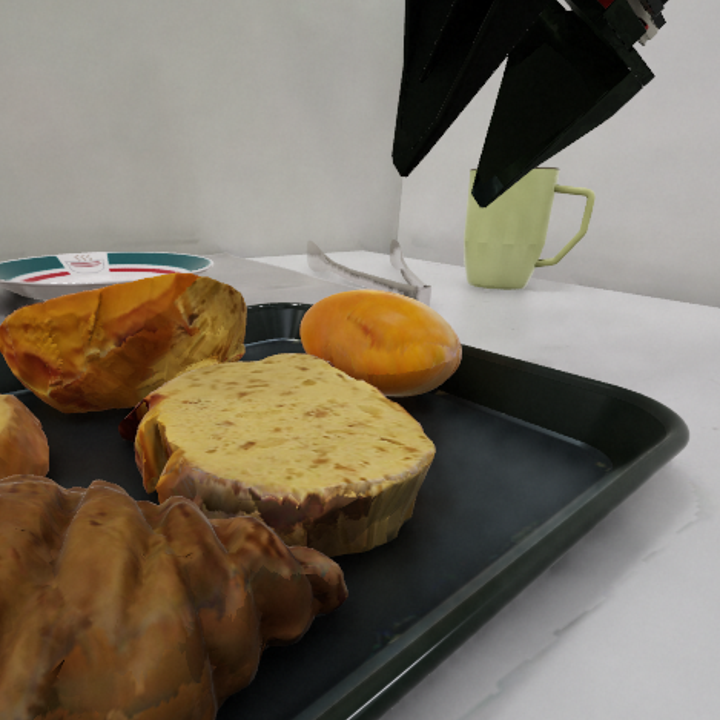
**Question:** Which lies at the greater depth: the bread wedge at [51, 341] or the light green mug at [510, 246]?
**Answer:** The light green mug is the farther one.

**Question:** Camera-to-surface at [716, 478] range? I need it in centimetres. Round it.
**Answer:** I'd estimate 19 cm.

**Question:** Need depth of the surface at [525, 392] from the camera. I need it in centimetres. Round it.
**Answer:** Estimated at 22 cm.

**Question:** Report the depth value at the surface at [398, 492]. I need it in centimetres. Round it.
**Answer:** About 12 cm.

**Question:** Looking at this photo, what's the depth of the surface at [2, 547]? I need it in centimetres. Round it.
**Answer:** Somewhere near 7 cm.

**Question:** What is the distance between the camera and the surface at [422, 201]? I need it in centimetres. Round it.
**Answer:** 86 cm or so.

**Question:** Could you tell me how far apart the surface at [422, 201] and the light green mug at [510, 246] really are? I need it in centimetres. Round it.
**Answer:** They're about 38 cm apart.

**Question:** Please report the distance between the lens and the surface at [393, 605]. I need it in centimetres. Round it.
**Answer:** About 11 cm from the camera.

